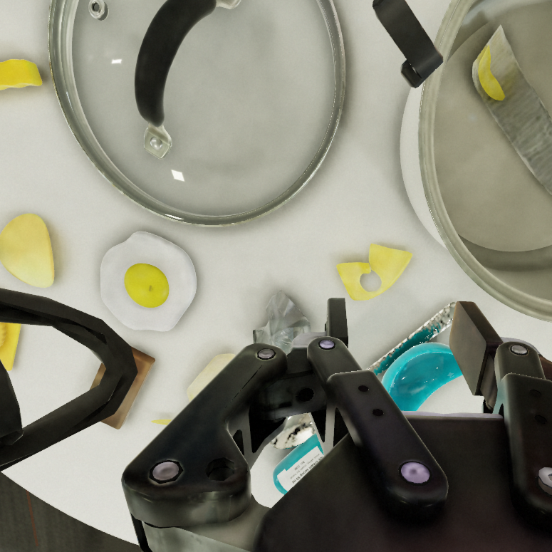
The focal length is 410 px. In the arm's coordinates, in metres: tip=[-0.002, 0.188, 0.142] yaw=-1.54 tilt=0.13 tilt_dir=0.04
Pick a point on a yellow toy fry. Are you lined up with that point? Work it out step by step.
Yellow toy fry: pixel (18, 69)
Going straight down, the gripper lands at: (371, 263)
Gap right in the image ~ -0.211 m
Gap up in the image ~ 0.108 m
Image right, in the arm's axes = (cos(yaw), sin(yaw)) = (cos(-1.54), sin(-1.54)) = (0.031, -1.000)
Image up, in the arm's axes = (-sin(yaw), cos(yaw)) = (1.000, 0.031)
Move = gap right * image right + gap up * image up = -0.211 * (0.031, -1.000) + 0.108 * (1.000, 0.031) = (0.101, 0.214) m
Target = tip + move = (-0.002, 0.188) + (0.101, 0.214) = (0.099, 0.402) m
Length of the move = sqrt(0.101**2 + 0.214**2) = 0.237 m
Lined up (within 0.02 m)? 0.237 >= 0.02, so no
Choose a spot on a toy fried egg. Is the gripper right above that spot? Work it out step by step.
Toy fried egg: pixel (134, 282)
Going straight down, the gripper lands at: (371, 263)
Gap right in the image ~ -0.161 m
Gap up in the image ~ -0.015 m
Image right, in the arm's axes = (cos(yaw), sin(yaw)) = (cos(-1.54), sin(-1.54)) = (0.031, -1.000)
Image up, in the arm's axes = (-sin(yaw), cos(yaw)) = (1.000, 0.031)
Move = gap right * image right + gap up * image up = -0.161 * (0.031, -1.000) + (-0.015) * (1.000, 0.031) = (-0.020, 0.161) m
Target = tip + move = (-0.002, 0.188) + (-0.020, 0.161) = (-0.022, 0.349) m
Length of the move = sqrt((-0.020)**2 + 0.161**2) = 0.162 m
Lined up (within 0.02 m)? 0.162 >= 0.02, so no
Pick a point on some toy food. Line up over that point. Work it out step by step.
Toy food: pixel (28, 231)
Going straight down, the gripper lands at: (371, 263)
Gap right in the image ~ -0.229 m
Gap up in the image ~ 0.016 m
Image right, in the arm's axes = (cos(yaw), sin(yaw)) = (cos(-1.54), sin(-1.54)) = (0.031, -1.000)
Image up, in the arm's axes = (-sin(yaw), cos(yaw)) = (1.000, 0.031)
Move = gap right * image right + gap up * image up = -0.229 * (0.031, -1.000) + 0.016 * (1.000, 0.031) = (0.009, 0.229) m
Target = tip + move = (-0.002, 0.188) + (0.009, 0.229) = (0.007, 0.417) m
Length of the move = sqrt(0.009**2 + 0.229**2) = 0.229 m
Lined up already (within 0.02 m)? 0.229 >= 0.02, so no
